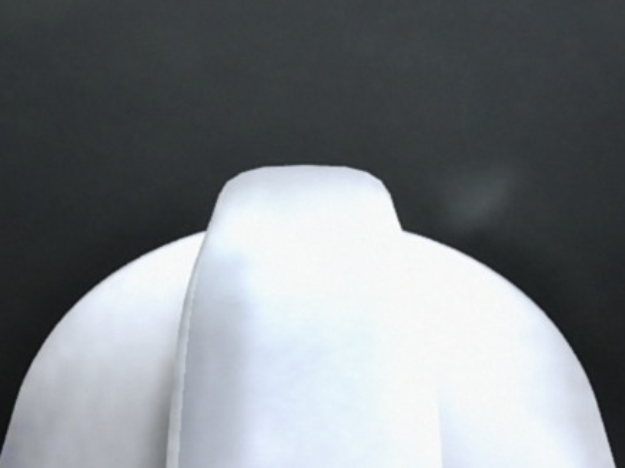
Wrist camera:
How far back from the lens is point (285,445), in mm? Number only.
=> 127
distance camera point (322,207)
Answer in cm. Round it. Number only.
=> 18
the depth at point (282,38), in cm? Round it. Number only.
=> 24
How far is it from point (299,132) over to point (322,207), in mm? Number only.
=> 70
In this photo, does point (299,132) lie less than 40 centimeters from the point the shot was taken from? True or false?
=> True
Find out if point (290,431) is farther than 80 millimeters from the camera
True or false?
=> True
